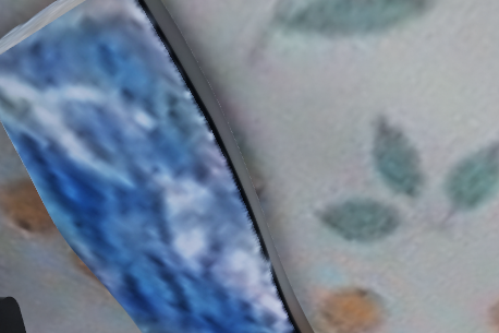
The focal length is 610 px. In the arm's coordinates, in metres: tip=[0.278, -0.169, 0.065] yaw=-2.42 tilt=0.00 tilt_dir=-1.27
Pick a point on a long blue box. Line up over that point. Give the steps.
Long blue box: at (174, 215)
Spot straight below the gripper: (278, 96)
Offset right in the image ~ -0.029 m
Offset up in the image ~ -0.027 m
Image right, in the arm's axes = (cos(yaw), sin(yaw)) = (cos(-2.42), sin(-2.42)) = (-0.751, -0.661)
Image up, in the arm's axes = (-sin(yaw), cos(yaw)) = (0.661, -0.751)
Move = offset right * image right + offset up * image up = -0.029 * (-0.751, -0.661) + (-0.027) * (0.661, -0.751) = (0.004, 0.039) m
Target = tip + move = (0.278, -0.169) + (0.004, 0.039) = (0.282, -0.130) m
Length of the move = sqrt(0.004**2 + 0.039**2) = 0.039 m
Already lined up (within 0.02 m)? 0.039 >= 0.02, so no
